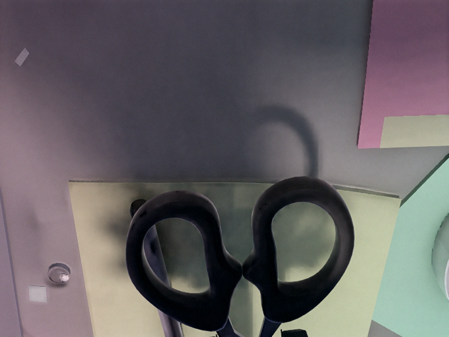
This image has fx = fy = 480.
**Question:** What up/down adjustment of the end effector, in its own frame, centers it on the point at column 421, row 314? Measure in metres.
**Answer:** Down by 0.018 m.

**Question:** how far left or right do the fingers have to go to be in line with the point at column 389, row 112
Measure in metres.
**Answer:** Right by 0.047 m.

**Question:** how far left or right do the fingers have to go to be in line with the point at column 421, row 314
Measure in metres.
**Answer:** Right by 0.081 m.

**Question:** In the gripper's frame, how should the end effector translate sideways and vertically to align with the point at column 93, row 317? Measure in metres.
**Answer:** Left by 0.065 m; down by 0.014 m.

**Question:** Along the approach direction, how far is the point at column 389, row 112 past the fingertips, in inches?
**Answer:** 0.7 in.

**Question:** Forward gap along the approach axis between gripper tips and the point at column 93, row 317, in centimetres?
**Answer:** 3.6 cm.

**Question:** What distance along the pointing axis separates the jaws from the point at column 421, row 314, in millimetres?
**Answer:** 39 mm.

